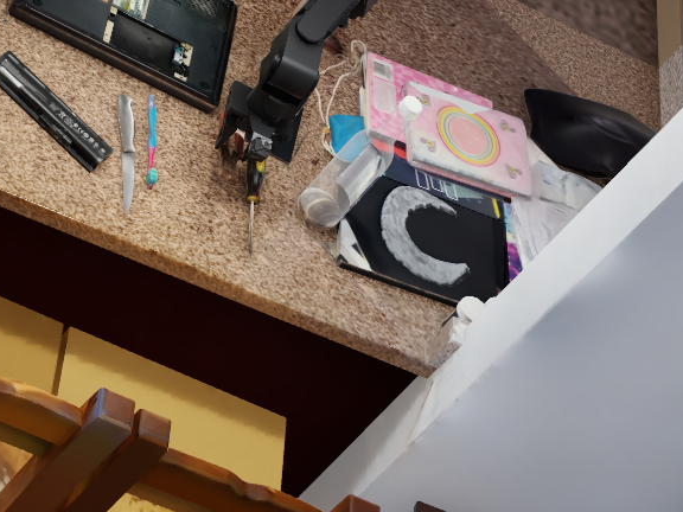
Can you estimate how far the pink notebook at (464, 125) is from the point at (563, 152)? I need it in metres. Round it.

0.2

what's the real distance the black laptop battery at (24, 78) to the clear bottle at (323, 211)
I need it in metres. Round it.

0.5

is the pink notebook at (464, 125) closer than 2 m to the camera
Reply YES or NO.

NO

